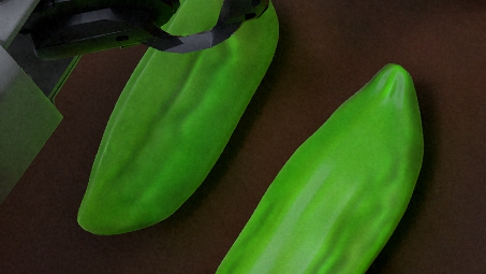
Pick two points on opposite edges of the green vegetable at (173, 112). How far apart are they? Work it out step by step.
Real size: about 4.9 cm
Opposite edges: (125, 86), (227, 141)
Apparent size = sqrt((227 - 125)^2 + (141 - 86)^2) = 116 px
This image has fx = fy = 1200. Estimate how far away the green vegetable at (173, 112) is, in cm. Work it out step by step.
Distance from the camera = focal length * real size / apparent size = 1200 * 4.9 / 116 = 50.7 cm
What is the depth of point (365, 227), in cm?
43.5
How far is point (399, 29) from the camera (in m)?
0.489
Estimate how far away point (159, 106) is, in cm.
48.0
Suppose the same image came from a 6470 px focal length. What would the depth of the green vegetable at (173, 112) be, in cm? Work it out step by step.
Distance from the camera = focal length * real size / apparent size = 6470 * 4.9 / 116 = 273.3 cm
